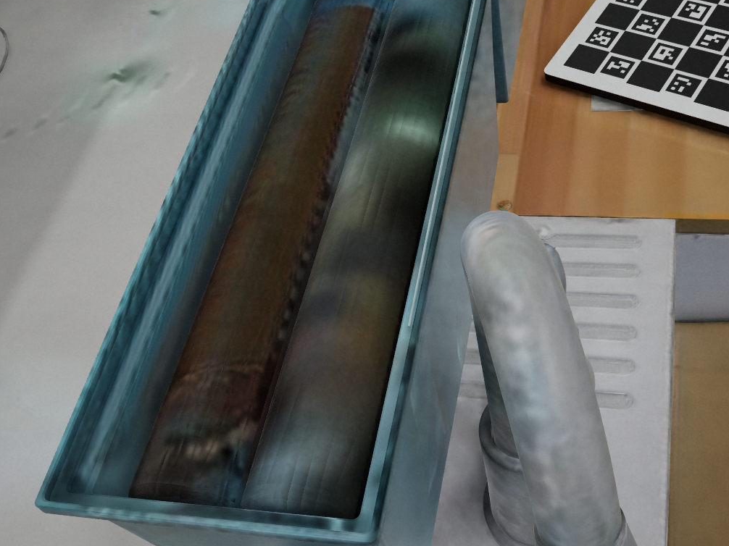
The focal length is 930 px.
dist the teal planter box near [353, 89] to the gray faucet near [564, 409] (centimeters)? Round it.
21 centimeters or so.
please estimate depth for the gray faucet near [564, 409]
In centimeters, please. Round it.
20 centimeters from the camera.
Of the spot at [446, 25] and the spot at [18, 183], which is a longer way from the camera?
The spot at [18, 183] is further.
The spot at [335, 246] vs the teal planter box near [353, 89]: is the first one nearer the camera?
yep
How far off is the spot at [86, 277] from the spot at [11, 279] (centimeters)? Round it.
Straight line: 13 centimeters.
